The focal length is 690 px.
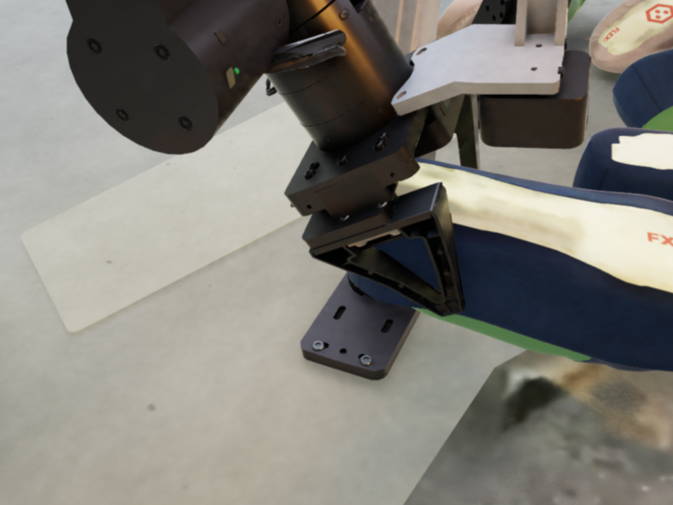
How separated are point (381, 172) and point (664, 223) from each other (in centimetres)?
16.1

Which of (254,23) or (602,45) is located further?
(602,45)

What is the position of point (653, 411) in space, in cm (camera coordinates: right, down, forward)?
(17.8, 8.9, 38.8)

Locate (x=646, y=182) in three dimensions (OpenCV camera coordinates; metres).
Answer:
(0.187, -0.042, 0.416)

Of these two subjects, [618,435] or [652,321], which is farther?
[618,435]

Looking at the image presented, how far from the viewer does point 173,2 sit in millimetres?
210

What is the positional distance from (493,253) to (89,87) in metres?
0.190

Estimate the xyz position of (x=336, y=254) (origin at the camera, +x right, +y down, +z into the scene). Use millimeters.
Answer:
(0, 1, 330)

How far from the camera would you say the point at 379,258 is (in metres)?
0.334

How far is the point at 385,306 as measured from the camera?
0.539m

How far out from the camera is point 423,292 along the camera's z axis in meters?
0.341

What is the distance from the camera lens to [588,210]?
0.351m

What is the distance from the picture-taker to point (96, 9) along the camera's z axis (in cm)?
21.5

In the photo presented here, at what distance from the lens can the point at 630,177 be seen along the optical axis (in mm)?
418

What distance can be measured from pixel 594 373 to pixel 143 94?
0.308m

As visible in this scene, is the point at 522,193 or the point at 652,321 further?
the point at 522,193

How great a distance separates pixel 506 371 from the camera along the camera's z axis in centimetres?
41.9

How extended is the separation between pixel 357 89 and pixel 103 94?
0.347ft

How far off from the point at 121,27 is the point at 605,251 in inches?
9.29

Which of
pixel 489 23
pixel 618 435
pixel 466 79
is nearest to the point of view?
pixel 466 79

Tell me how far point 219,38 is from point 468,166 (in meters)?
0.190

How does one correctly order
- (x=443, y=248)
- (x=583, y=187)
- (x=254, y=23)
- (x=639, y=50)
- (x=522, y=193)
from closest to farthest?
(x=254, y=23) → (x=443, y=248) → (x=522, y=193) → (x=583, y=187) → (x=639, y=50)

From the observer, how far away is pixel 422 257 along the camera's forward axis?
33.6 centimetres
